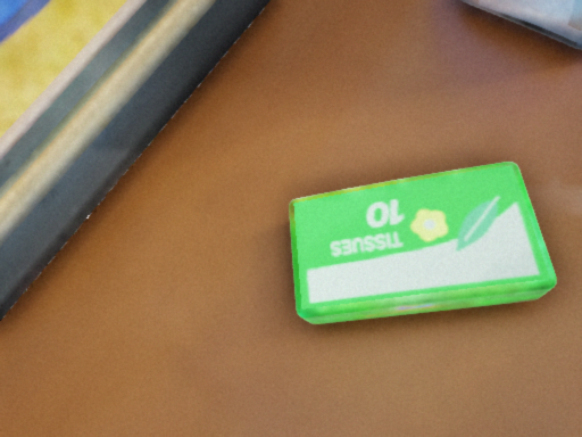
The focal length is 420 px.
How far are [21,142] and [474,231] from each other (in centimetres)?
18.5

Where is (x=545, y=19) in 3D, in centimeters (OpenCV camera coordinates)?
(10.4, -8.1, 17.1)

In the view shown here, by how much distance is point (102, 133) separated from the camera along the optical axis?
7.40 inches

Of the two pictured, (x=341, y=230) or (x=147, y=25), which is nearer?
(x=341, y=230)

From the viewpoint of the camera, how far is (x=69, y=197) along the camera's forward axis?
18.9 cm

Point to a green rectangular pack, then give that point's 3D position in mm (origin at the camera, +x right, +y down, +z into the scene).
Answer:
(379, 270), at (29, 17, 139)

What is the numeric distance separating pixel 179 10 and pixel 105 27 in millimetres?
34

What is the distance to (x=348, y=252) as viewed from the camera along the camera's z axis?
0.472ft

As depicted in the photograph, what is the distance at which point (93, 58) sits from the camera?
0.19m

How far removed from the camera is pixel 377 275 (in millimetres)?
138

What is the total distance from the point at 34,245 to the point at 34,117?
0.06 metres

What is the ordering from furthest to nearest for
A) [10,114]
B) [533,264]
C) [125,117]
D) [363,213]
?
[125,117] → [10,114] → [363,213] → [533,264]

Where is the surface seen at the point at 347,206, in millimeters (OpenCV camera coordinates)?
(20, -4, 150)

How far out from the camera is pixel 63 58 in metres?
0.18

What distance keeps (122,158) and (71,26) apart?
0.06m

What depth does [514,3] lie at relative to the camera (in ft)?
0.57

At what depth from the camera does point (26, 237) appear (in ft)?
0.60

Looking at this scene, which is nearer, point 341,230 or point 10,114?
point 341,230
